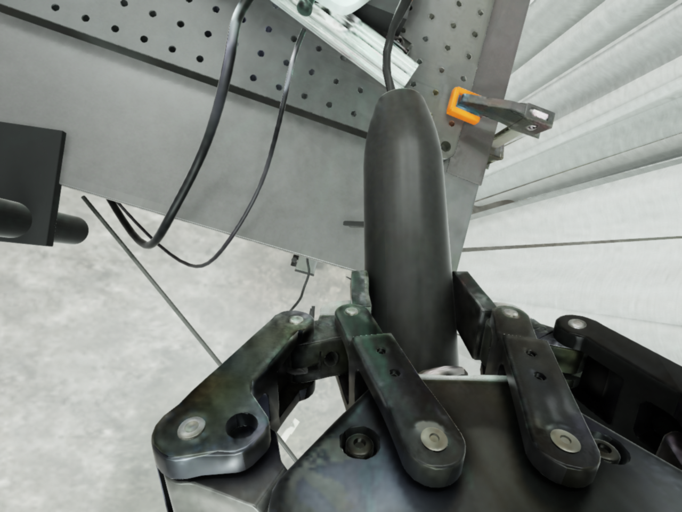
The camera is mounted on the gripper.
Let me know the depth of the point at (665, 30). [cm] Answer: 63.2 cm
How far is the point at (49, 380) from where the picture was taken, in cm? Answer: 119.5 cm
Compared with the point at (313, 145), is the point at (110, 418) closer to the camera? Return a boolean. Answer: false
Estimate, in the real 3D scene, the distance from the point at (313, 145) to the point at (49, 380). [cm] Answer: 135.0 cm
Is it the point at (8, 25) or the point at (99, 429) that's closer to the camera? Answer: the point at (8, 25)
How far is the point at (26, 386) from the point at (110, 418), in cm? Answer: 28.1 cm
